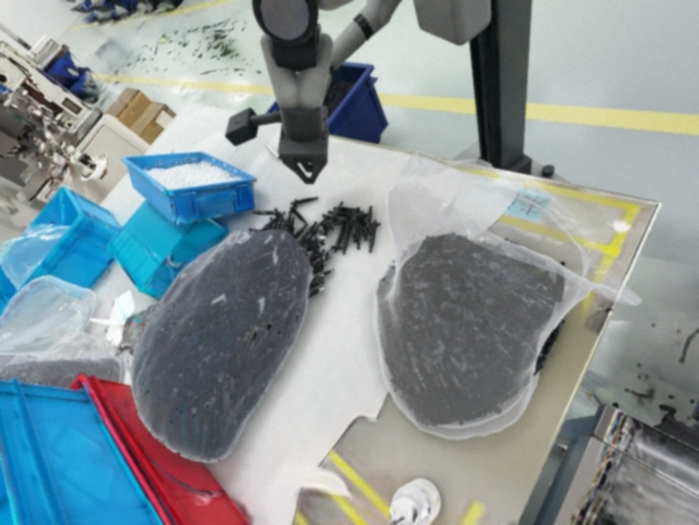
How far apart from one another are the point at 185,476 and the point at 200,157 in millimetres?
647

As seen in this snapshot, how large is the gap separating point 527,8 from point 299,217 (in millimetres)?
746

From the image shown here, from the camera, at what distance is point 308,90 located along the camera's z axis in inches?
15.43

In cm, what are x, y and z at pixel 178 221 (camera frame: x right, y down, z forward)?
(-29.4, -7.1, 55.0)

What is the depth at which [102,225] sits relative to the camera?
0.758m

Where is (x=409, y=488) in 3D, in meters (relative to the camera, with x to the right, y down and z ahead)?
(0.055, 0.209, 0.297)

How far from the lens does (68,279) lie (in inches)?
29.49

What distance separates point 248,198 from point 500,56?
72.9 centimetres

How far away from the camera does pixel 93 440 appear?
0.393m

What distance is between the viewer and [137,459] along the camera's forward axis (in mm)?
379

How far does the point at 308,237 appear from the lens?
0.552 m

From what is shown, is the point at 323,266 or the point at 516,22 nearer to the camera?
the point at 323,266

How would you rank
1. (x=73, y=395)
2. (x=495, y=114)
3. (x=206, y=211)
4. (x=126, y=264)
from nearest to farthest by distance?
(x=73, y=395)
(x=206, y=211)
(x=126, y=264)
(x=495, y=114)

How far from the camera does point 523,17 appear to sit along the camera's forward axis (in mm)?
766

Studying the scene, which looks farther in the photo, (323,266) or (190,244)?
(190,244)

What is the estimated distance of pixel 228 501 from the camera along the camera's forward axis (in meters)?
0.412

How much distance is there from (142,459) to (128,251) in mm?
429

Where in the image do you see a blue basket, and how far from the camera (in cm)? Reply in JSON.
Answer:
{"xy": [179, 202], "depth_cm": 53.8}
